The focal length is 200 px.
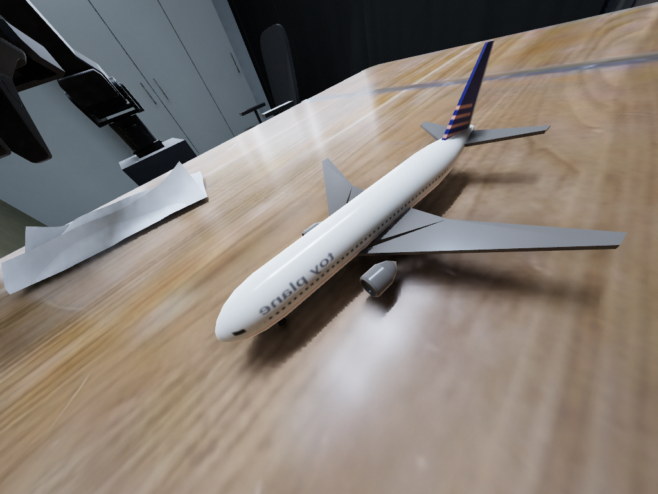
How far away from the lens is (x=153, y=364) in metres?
0.077

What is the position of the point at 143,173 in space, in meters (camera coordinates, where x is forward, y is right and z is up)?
(0.434, -0.409, 0.161)

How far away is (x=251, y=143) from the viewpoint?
0.877ft

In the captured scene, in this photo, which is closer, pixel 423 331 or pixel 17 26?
pixel 423 331

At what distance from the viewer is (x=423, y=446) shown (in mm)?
45

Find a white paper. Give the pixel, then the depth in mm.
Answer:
(130, 211), 170 mm

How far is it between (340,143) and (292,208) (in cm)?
9.6

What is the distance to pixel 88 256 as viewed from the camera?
15.2cm

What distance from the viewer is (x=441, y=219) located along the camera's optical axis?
68 millimetres

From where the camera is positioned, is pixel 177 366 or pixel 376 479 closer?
pixel 376 479

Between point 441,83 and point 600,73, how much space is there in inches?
4.88

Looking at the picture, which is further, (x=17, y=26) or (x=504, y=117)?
(x=17, y=26)

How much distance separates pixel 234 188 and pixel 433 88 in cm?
24.3

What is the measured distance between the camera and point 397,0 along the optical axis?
3.891 ft

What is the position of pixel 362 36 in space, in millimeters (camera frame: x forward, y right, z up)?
(1421, 243, 1514)

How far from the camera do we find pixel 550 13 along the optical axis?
0.878m

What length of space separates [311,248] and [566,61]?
0.962 feet

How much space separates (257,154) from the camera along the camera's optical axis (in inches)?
8.98
